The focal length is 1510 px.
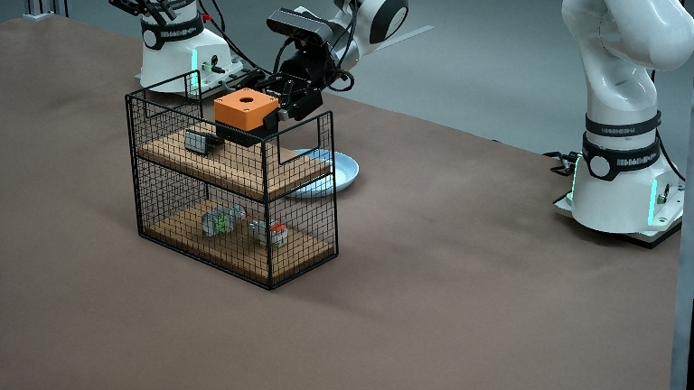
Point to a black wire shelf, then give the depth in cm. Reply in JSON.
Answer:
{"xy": [243, 257], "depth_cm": 236.0}

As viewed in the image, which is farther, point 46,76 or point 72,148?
point 46,76

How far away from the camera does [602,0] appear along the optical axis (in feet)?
7.639

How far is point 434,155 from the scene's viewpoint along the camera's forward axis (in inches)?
110.66

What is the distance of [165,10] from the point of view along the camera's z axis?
2712 millimetres

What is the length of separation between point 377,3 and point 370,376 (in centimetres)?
62.8

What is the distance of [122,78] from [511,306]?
126.7cm

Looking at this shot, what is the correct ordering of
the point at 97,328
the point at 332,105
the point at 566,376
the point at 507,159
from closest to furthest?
1. the point at 566,376
2. the point at 97,328
3. the point at 507,159
4. the point at 332,105

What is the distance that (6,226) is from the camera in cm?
257.5

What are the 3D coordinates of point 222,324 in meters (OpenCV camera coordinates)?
(-0.185, 0.193, 2.250)

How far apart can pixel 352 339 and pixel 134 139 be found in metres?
0.530

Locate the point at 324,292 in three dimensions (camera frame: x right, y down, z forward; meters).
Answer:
(-0.034, 0.152, 2.333)

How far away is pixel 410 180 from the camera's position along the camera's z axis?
2712 mm

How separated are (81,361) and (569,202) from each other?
86.5 centimetres

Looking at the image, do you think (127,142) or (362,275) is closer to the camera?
(362,275)

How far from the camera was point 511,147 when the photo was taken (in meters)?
2.838

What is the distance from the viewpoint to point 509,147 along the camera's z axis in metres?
2.838

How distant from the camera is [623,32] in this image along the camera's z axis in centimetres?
227.0
